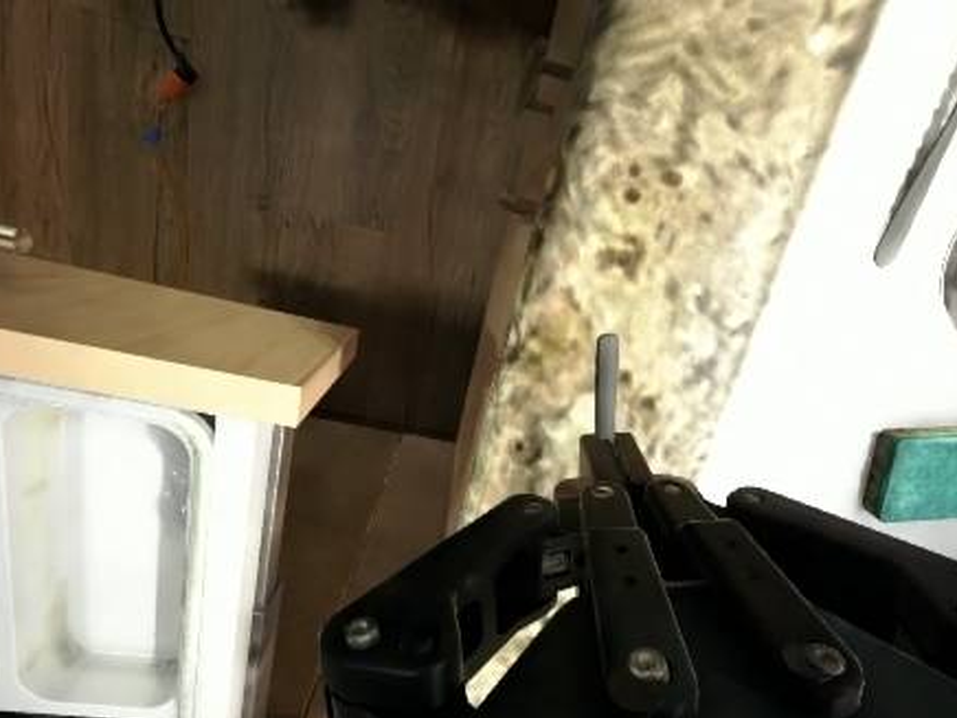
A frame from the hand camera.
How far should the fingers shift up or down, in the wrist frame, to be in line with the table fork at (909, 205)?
Offset is 8.7 cm up.
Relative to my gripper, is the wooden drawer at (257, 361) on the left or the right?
Pretty sure it's left.
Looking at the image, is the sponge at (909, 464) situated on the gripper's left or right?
That's right.
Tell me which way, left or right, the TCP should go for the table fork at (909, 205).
Hmm, right.
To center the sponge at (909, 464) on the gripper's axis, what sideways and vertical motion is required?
You'd move 26.1 cm right and 9.1 cm down.
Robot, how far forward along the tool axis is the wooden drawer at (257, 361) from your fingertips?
7.8 cm from the fingertips.
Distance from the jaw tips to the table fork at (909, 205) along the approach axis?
Looks like 17.6 cm.
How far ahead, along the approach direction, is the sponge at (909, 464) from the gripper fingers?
Something like 16.7 cm.
